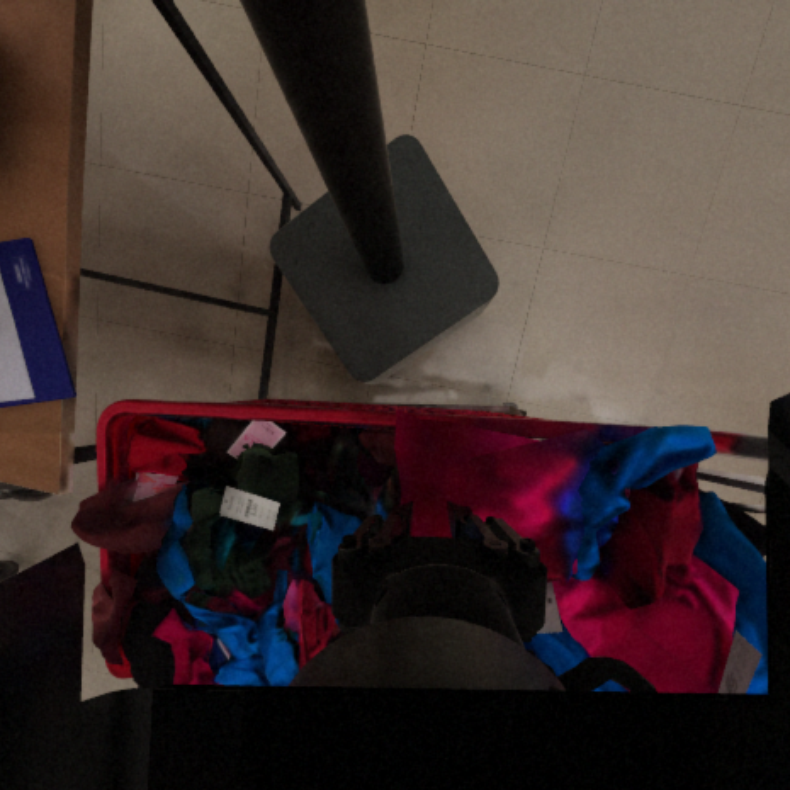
[request] How far is the spot at 237,561 from my fingertips? Round it. Use a full sentence.
[reply] From the fingertips, the distance to the spot at 237,561 comes to 14 in.
[request] Sideways, where's the spot at 174,485 compared to the fingertips? Round it. Use a full sentence.
[reply] To line the gripper up with the spot at 174,485, it needs to move 15 in left.
[request] The spot at 158,405 — how much sideways and how much up or down to line up? Round it. Use a full sentence.
[reply] Aiming the tool tip at the spot at 158,405 without moving forward requires 14 in left and 4 in up.
[request] What's the z-distance of the spot at 158,405 from the camera? Round it. Use a full sentence.
[reply] From the look of it, the spot at 158,405 is 14 in from the camera.
[request] How far is the spot at 174,485 beyond where the jaws currently end, along the gripper axis? Round it. Use a full sentence.
[reply] The remaining forward travel before the fingers are even with the spot at 174,485 is 7 in.
